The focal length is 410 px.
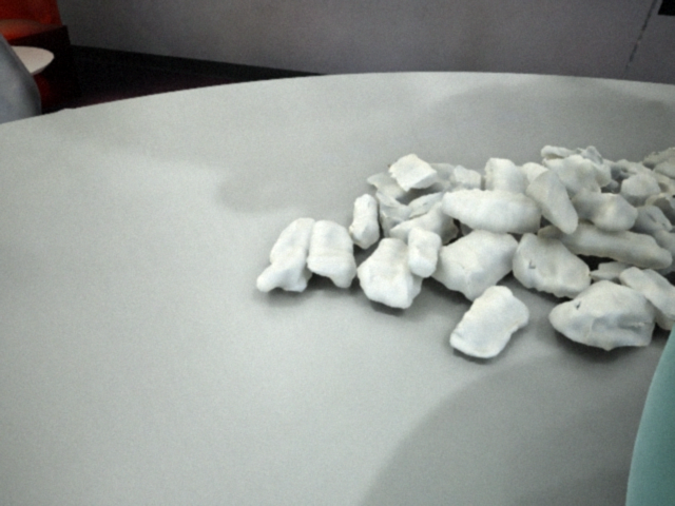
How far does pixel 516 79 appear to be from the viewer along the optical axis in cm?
33.4

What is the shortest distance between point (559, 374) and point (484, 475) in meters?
0.041

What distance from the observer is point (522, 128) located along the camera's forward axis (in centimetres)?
25.9

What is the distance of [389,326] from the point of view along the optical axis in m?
0.135

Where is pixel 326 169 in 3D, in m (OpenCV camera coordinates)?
(-0.006, -0.045, 0.220)

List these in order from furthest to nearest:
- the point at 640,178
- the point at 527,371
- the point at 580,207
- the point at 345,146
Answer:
the point at 345,146 > the point at 640,178 > the point at 580,207 > the point at 527,371

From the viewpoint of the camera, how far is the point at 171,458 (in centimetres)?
10.3

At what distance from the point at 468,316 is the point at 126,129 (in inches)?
9.68

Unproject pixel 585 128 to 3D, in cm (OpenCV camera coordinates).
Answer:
(15.5, -7.8, 25.7)

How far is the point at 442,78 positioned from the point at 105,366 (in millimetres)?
320

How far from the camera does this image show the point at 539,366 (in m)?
0.122

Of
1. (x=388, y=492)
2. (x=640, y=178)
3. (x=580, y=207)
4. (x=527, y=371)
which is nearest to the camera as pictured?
(x=388, y=492)

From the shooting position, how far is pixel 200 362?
12.5 cm

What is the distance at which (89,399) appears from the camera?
116mm

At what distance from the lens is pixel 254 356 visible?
4.97 inches

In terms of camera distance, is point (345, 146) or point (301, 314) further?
point (345, 146)

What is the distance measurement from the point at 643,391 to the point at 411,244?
0.255 ft

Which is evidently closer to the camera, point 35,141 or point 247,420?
point 247,420

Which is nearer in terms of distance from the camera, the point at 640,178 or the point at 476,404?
the point at 476,404

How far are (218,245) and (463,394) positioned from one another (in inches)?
4.30

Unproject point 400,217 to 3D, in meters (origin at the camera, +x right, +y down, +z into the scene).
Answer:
(0.027, -0.015, 0.174)

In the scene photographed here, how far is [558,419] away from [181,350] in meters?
0.110

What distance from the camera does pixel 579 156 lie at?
0.173 meters
